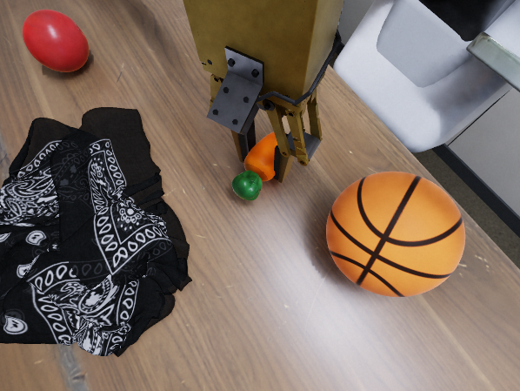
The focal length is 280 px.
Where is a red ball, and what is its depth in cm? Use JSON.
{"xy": [56, 32], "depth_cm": 36.8}
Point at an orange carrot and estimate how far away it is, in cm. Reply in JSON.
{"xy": [250, 179], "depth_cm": 29.9}
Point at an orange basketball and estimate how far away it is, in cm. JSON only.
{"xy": [421, 225], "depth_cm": 20.6}
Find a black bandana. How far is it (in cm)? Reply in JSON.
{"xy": [109, 282], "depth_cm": 25.8}
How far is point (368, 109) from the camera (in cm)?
38.2
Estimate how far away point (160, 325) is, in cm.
30.0
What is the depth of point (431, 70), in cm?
53.2
